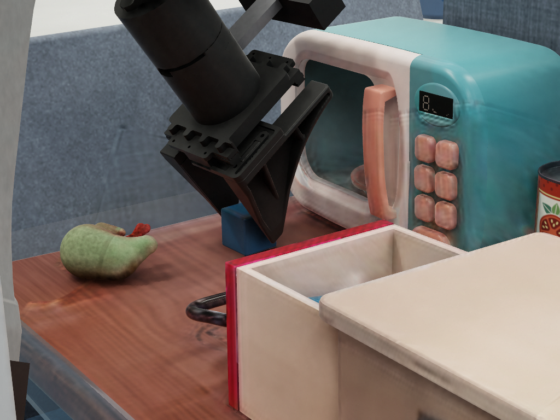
* **the surface at column 201, row 279 distance from viewpoint:** 75.6 cm.
* **viewer distance to the green toy near column 98, row 244:** 73.9 cm.
* **the surface at column 286, row 141-the surface at column 112, row 158 closer to camera:** The surface at column 286, row 141.
* **more distant: the surface at column 377, row 302 or the surface at column 417, row 68:** The surface at column 417, row 68.
* **the surface at column 438, row 349 distance to camera:** 42.7 cm.
* **sensor-to-surface at column 443, row 77 distance:** 70.5 cm.
